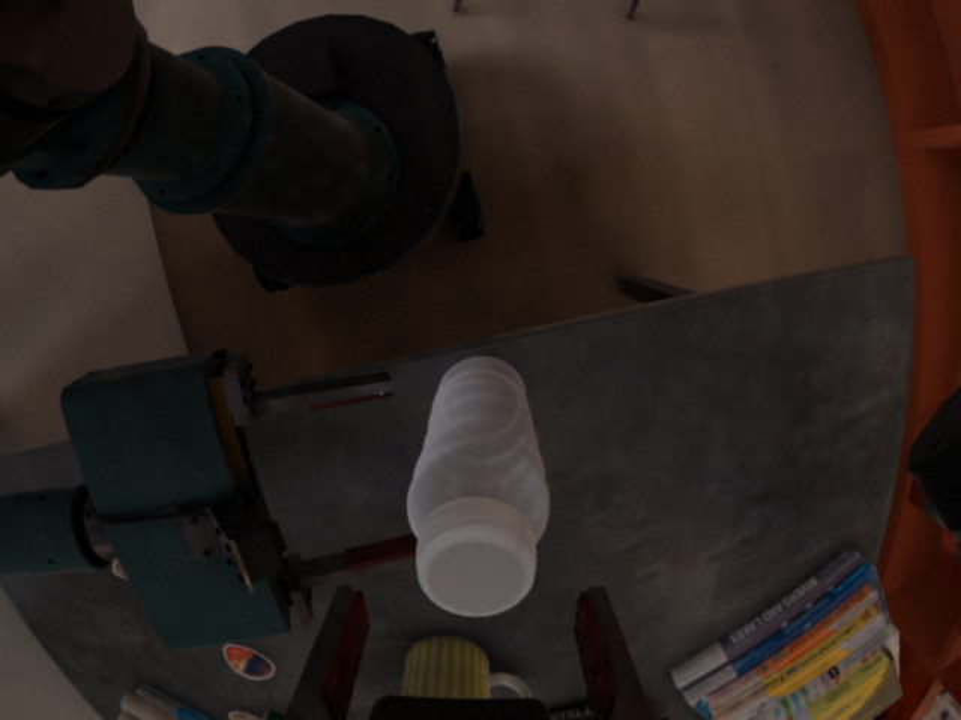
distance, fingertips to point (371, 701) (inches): 17.0
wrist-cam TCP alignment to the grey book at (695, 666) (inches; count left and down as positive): [-8.8, +11.9]
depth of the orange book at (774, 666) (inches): 13.9
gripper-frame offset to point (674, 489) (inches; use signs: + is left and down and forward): [-6.2, +3.3, +8.3]
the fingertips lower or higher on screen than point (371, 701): higher
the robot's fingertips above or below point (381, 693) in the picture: above
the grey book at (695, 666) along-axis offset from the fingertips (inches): 7.7
